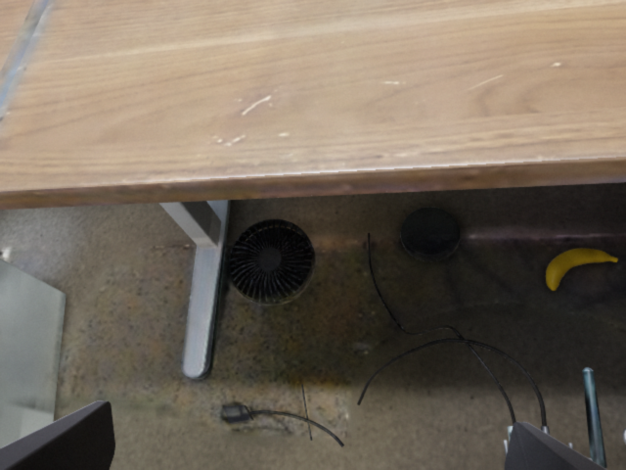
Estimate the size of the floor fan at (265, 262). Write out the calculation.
Real span ≈ 21.2 cm
Edge pixels: (228, 262), (315, 262)
Apparent span = 315 - 228 = 87 px
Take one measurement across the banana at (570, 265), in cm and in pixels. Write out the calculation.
Real span ≈ 13.5 cm
Edge pixels: (545, 277), (602, 251)
Apparent span = √((602 - 545)² + (277 - 251)²) = 63 px
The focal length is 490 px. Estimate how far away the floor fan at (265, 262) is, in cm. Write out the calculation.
Depth = focal length · real span / apparent span = 490 · 21.2 / 87 = 119.4 cm
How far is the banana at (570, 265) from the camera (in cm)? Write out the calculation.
Depth = focal length · real span / apparent span = 490 · 13.5 / 63 = 105.0 cm
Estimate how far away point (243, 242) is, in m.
1.168
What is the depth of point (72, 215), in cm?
141.3
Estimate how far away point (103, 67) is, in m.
0.343
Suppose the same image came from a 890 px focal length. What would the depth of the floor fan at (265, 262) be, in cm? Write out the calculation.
Depth = focal length · real span / apparent span = 890 · 21.2 / 87 = 216.9 cm
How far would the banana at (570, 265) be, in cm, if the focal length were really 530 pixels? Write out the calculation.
Depth = focal length · real span / apparent span = 530 · 13.5 / 63 = 113.6 cm
